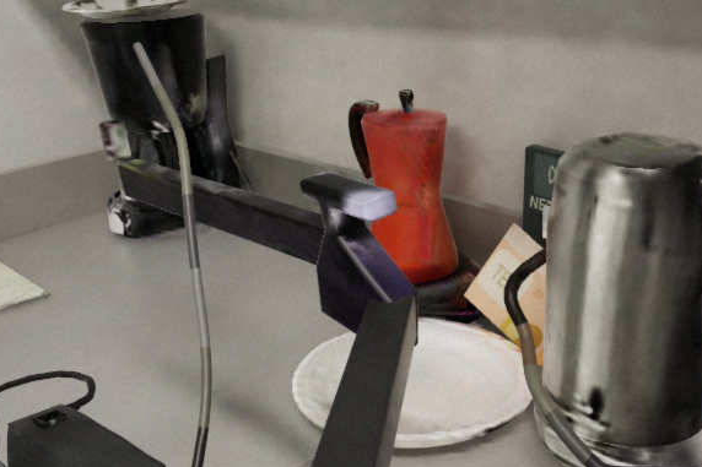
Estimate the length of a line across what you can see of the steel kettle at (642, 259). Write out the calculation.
Physical span ≈ 25.4 cm
Edges: (638, 447), (646, 130)
Span in the image = √((646 − 638)² + (447 − 130)²) = 317 px
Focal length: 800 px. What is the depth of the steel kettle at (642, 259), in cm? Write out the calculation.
Distance = focal length × physical span ÷ span in the image = 800 × 25.4 ÷ 317 = 64.1 cm
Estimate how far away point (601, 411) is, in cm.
65.0
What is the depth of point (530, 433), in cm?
73.0
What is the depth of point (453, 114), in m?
0.996
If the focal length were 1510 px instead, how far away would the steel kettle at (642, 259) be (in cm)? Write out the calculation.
Distance = focal length × physical span ÷ span in the image = 1510 × 25.4 ÷ 317 = 121.0 cm
